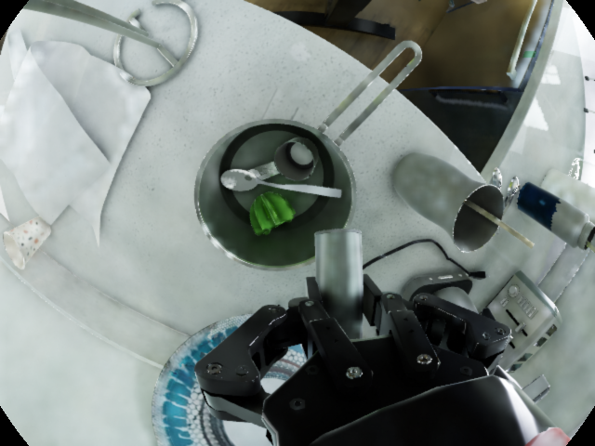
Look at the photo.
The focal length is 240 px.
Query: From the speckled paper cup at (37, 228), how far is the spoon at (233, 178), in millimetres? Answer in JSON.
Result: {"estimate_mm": 470}
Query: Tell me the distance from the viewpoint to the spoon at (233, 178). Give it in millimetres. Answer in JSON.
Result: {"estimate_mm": 318}
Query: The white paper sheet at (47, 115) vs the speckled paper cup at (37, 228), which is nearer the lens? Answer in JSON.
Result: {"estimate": "white paper sheet"}
